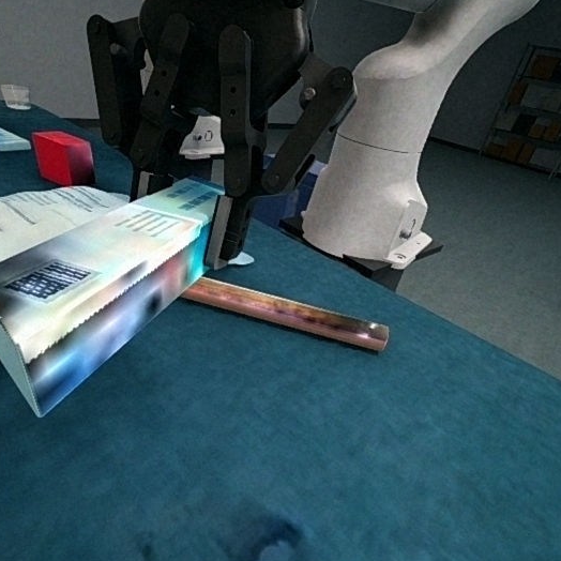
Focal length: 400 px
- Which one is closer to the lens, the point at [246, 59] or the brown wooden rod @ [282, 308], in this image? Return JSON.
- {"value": "point at [246, 59]"}
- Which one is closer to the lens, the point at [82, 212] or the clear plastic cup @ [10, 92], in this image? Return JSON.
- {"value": "point at [82, 212]"}
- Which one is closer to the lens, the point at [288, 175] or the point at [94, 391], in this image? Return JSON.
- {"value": "point at [288, 175]"}
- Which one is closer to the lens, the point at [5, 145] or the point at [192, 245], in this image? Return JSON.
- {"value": "point at [192, 245]"}
